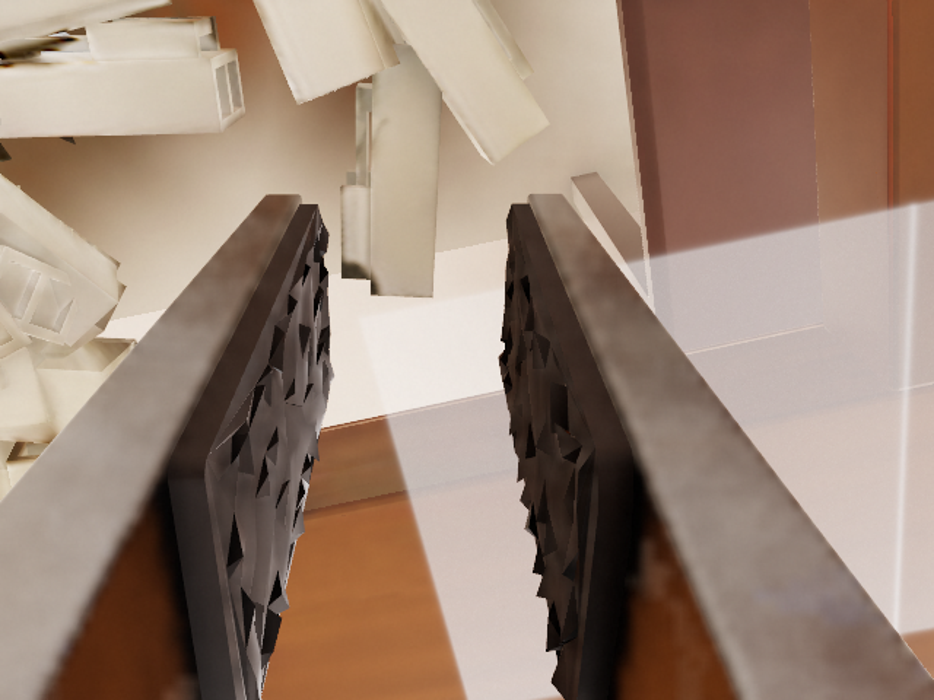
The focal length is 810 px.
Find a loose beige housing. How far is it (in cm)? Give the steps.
Location: (380, 250)
Edges: (384, 296), (396, 43)
Size in the image = sqrt((396 - 384)^2 + (296 - 43)^2) = 253 px
True size ≈ 2.8 cm
Depth = focal length * true size / size in the image = 810 * 2.8 / 253 = 9.0 cm
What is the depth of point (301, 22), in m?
0.081
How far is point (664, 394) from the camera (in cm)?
4.9
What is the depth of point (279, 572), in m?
0.062
